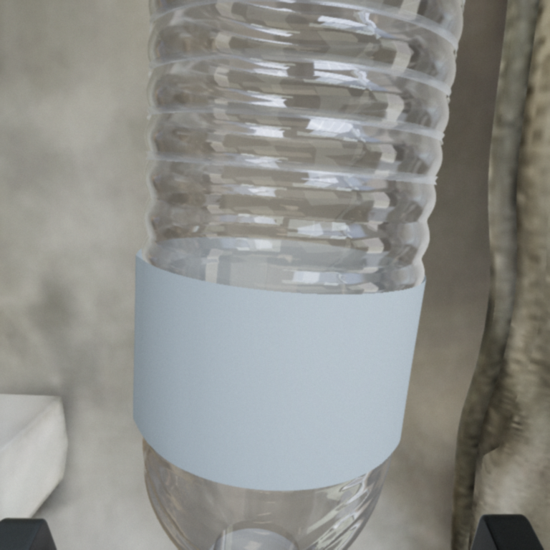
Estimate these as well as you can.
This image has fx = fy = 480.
Measured from the camera, point (541,90) is 7.7 centimeters away.
Of point (536,541) and point (526,433), the one farther from the camera is point (526,433).
The camera depth at point (498,94) is 8.2 centimeters.
